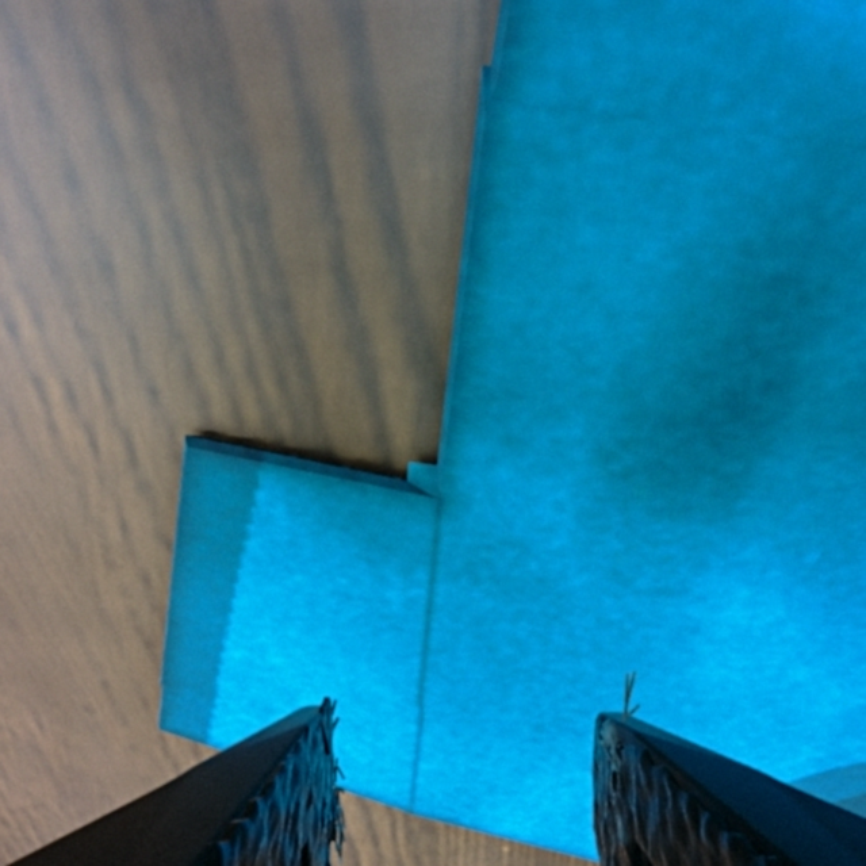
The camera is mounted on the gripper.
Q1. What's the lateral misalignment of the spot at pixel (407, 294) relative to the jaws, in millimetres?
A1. 8 millimetres left

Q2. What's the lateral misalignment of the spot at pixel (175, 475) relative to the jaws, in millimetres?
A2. 58 millimetres left

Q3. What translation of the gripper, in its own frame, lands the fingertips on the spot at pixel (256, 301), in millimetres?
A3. 35 millimetres left, 50 millimetres up and 53 millimetres forward

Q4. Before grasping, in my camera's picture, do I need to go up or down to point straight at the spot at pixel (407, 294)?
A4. Up

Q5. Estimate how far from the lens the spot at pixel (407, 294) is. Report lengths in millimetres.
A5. About 127 millimetres

